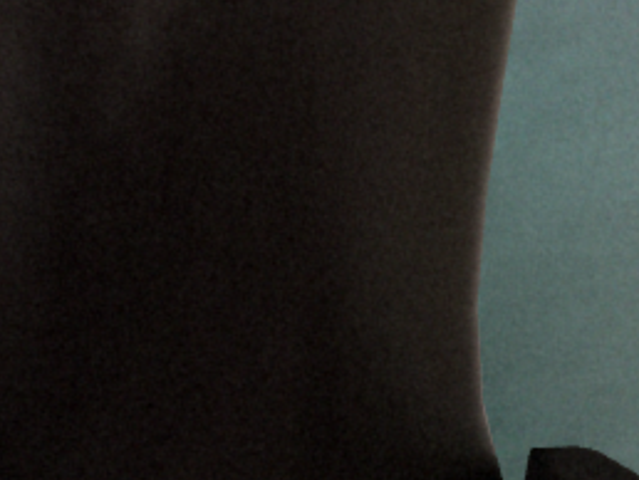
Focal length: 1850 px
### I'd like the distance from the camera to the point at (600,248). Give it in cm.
30.5 cm

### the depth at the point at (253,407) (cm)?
6.7 cm

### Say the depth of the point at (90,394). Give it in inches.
2.6 in

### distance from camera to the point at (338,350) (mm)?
67 mm

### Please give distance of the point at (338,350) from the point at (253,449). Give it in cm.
0.5 cm

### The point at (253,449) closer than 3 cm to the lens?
no

